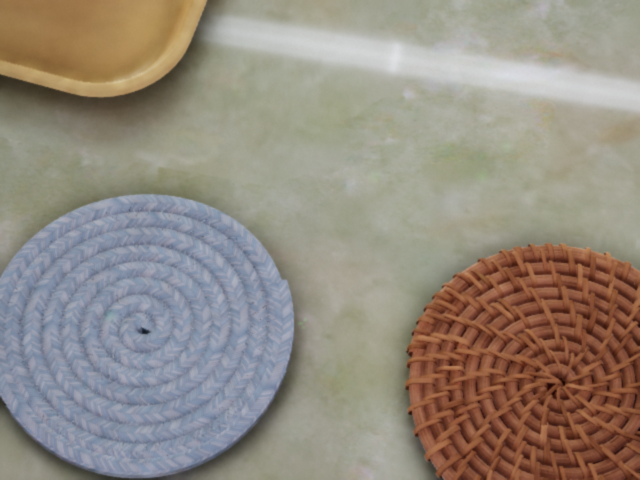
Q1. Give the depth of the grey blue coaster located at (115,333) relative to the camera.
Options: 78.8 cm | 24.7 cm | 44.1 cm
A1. 78.8 cm

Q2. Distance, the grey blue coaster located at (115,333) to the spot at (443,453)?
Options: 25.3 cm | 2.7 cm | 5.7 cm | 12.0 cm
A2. 12.0 cm

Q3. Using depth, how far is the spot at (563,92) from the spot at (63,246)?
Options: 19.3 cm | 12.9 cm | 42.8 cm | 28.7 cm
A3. 19.3 cm

